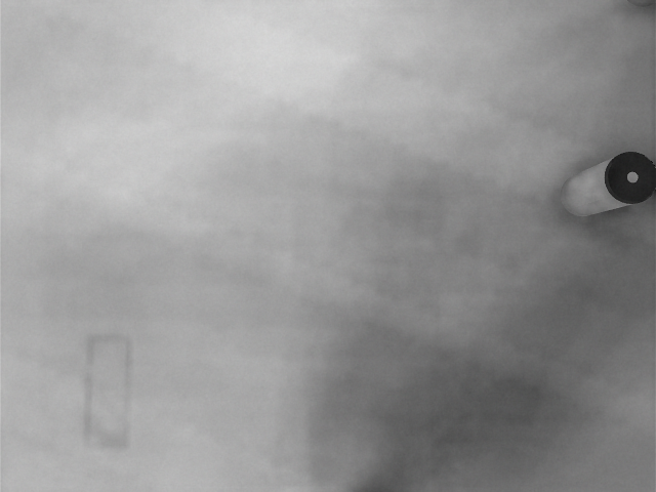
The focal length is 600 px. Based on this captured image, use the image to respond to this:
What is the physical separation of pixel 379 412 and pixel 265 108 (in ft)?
0.191

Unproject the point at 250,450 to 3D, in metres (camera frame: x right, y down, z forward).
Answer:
(-0.014, 0.036, 0.106)

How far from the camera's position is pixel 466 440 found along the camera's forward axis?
0.105 m

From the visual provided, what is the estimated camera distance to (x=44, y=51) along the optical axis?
11.1 centimetres

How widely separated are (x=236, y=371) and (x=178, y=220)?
0.095ft

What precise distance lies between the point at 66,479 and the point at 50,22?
83 millimetres

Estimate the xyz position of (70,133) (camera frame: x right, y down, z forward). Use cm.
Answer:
(-4.7, -2.1, 11.0)

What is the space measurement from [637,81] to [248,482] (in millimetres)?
99

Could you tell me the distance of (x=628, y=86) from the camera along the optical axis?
0.108m

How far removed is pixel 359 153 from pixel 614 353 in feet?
0.187

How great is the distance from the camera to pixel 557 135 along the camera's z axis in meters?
0.108

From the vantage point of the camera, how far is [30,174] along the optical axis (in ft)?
0.361

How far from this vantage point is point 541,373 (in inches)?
4.15

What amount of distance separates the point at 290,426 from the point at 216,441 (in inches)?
0.53

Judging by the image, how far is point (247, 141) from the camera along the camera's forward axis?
4.30 inches

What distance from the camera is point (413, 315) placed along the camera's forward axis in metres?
0.107

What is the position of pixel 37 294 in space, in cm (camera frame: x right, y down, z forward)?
(-5.3, 0.9, 10.9)

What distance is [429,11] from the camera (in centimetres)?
10.9
